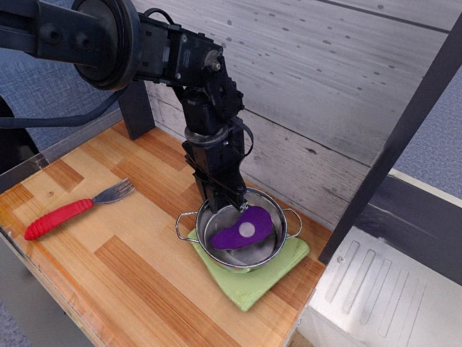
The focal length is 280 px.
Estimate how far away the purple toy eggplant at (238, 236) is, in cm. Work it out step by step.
Actual size ≈ 6.4 cm
Edges: (221, 250), (268, 213)
Apparent size = √((268 - 221)² + (250 - 213)²) = 60 px
Depth = focal length × actual size / apparent size = 280 × 6.4 / 60 = 29.9 cm
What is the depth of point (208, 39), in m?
0.19
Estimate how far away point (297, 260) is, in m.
0.31
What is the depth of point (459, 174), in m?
1.07
